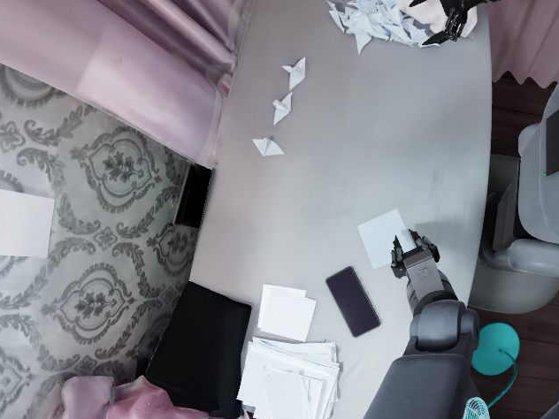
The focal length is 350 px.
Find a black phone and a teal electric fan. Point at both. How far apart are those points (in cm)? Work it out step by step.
Black phone: pixel (365, 318), depth ≈ 71.5 cm
Teal electric fan: pixel (494, 358), depth ≈ 110.6 cm
Difference in the image plane ≈ 82.5 cm
Depth difference = 110.6 − 71.5 = 39.1 cm
Distance = √(difference in the image plane² + depth difference²) = √(82.5² + 39.1²) = 91.3 cm
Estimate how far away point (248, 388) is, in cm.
78.4
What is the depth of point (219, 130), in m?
0.957
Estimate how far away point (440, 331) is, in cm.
38.4
